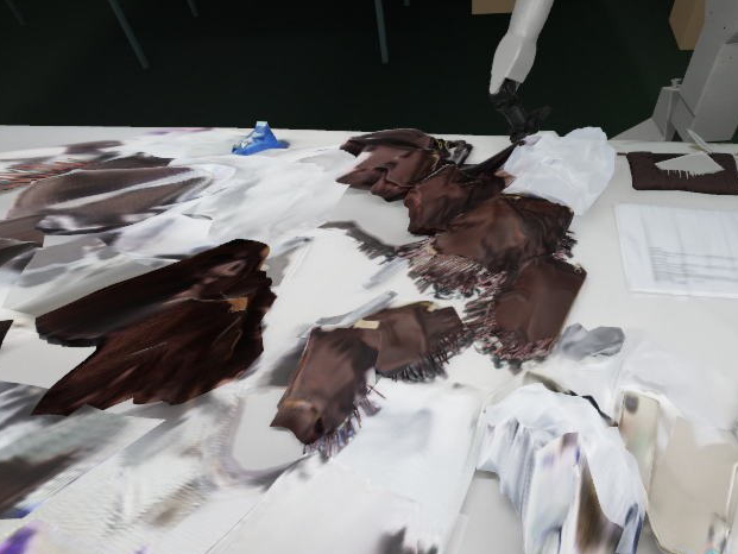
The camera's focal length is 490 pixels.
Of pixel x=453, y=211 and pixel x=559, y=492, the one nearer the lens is pixel x=559, y=492.
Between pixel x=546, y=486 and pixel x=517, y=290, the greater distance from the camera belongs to pixel x=517, y=290.
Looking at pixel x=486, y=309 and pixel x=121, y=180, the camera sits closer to pixel x=486, y=309.
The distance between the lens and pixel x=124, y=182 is 5.6 ft.
